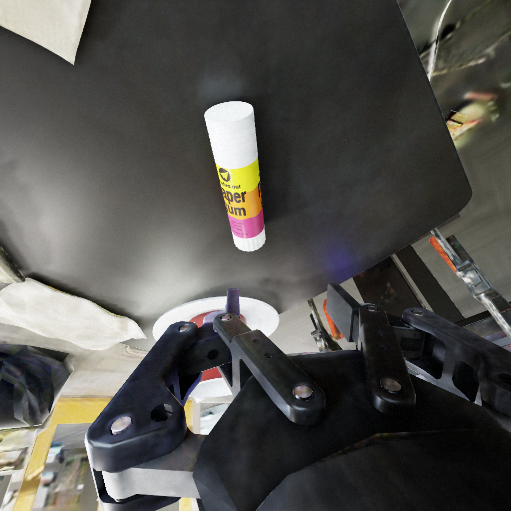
Operator: If I want the fingers aimed exactly at the glue stick, how do I shift them without going forward? Use a full sentence.
Robot: To face the glue stick head-on, the hand should translate 22 millimeters left and 66 millimeters up.
Operator: Need to align with the beige rectangular sheet @ (78, 313): what's my horizontal and vertical correction? Use a full sentence.
Robot: Depth aside, aligning with the beige rectangular sheet @ (78, 313) needs a move of 225 millimeters left and 77 millimeters down.
Operator: The spot at pixel (212, 53) — left of the gripper or not? Write 1 for yes and 0 for no.
Robot: 1
Operator: How far does the spot at pixel (456, 166) sit from the gripper fingertips? Use a full sentence.
Robot: Measured from the fingertips, the spot at pixel (456, 166) is 210 millimeters away.
Operator: Camera view: the spot at pixel (60, 215) left or right of the gripper? Use a full sentence.
Robot: With respect to the fingers, the spot at pixel (60, 215) is located on the left.
Operator: What vertical correction in the tool frame aligns the tool tip with the spot at pixel (60, 215)? Use a full sentence.
Robot: In the tool frame, the up-or-down offset from the tool line to the spot at pixel (60, 215) is 50 millimeters up.
